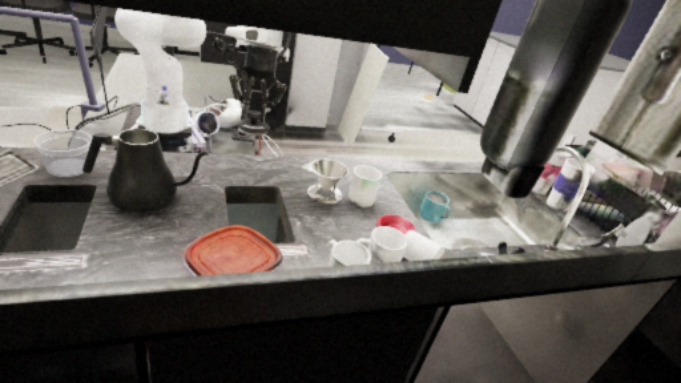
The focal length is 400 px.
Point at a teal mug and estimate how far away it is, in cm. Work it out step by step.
Location: (435, 208)
Opposite edges: (434, 191), (434, 223)
Span in pixels = 223 − 191 = 32 px
Physical span ≈ 11.5 cm
Distance from the camera = focal length × physical span ÷ span in pixels = 400 × 11.5 ÷ 32 = 143.8 cm
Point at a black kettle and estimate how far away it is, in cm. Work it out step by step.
Location: (149, 173)
Opposite edges: (127, 211), (155, 133)
Span in pixels = √((155 − 127)² + (211 − 133)²) = 83 px
Physical span ≈ 18.9 cm
Distance from the camera = focal length × physical span ÷ span in pixels = 400 × 18.9 ÷ 83 = 91.1 cm
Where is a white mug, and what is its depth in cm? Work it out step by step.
Location: (366, 192)
Opposite edges: (359, 205), (369, 166)
Span in pixels = √((369 − 359)² + (205 − 166)²) = 40 px
Physical span ≈ 11.8 cm
Distance from the camera = focal length × physical span ÷ span in pixels = 400 × 11.8 ÷ 40 = 118.0 cm
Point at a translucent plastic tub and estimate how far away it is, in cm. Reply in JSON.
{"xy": [56, 146], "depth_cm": 100.7}
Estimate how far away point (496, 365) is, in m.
1.679
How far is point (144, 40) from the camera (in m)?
1.198
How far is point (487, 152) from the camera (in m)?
0.739
